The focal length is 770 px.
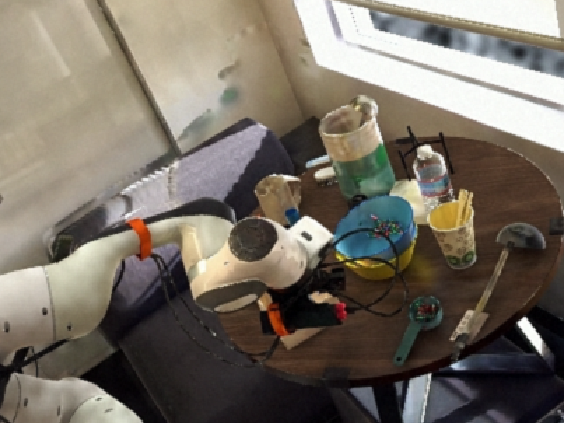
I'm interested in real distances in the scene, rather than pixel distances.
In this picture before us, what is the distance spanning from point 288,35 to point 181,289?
3.541 feet

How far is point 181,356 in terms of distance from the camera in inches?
103.61

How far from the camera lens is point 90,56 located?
2.860 metres

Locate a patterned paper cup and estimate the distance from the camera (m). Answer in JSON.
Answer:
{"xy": [444, 220], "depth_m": 1.537}

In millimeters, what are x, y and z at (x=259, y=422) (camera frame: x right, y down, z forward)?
(-72, 674, 2476)

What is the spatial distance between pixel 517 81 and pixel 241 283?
1493mm

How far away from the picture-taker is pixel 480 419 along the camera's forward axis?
1.748m

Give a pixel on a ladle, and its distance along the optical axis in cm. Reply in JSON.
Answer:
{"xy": [511, 231], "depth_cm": 145.6}

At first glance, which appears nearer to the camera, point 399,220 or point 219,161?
point 399,220

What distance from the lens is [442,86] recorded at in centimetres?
251.4

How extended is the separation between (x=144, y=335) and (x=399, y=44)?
140.5 cm

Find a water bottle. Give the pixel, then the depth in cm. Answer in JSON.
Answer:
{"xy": [424, 172], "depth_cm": 154.4}

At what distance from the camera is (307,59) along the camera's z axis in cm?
304.1

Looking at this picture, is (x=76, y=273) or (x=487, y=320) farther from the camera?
(x=487, y=320)

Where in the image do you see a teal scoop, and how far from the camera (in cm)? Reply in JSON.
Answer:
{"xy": [409, 335], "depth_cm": 140.8}

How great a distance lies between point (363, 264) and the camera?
1564 mm

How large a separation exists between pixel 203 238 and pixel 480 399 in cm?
92.9

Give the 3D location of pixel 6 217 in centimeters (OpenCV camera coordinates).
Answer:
(-104.3, 2.4, 291.2)

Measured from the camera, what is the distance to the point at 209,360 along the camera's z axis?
101.03 inches

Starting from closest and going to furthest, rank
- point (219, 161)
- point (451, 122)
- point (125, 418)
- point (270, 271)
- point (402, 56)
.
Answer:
point (270, 271) → point (125, 418) → point (451, 122) → point (402, 56) → point (219, 161)

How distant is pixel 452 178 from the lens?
1769mm
